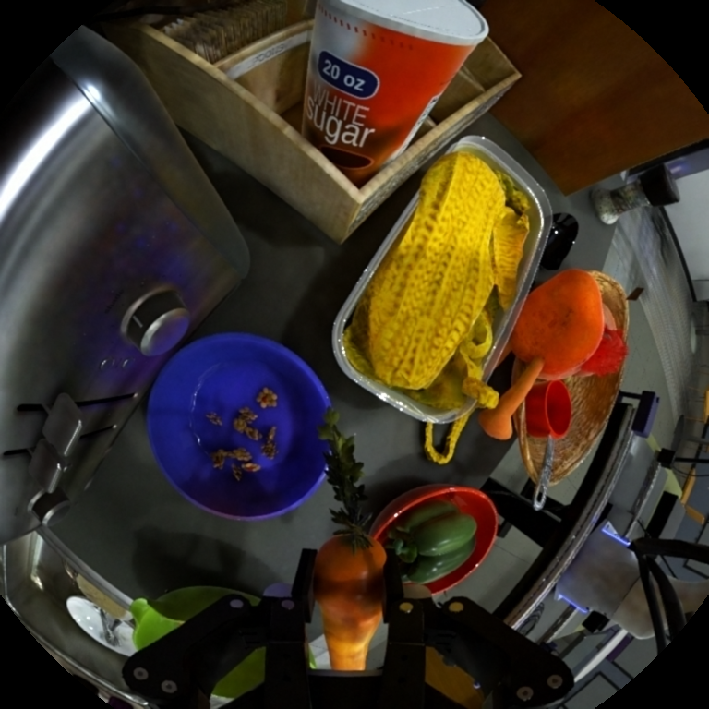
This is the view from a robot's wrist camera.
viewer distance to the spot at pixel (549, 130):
23.1 cm
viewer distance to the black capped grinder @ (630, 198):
24.5 cm
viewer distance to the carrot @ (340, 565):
10.3 cm
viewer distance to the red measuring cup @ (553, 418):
26.9 cm
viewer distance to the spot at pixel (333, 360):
24.6 cm
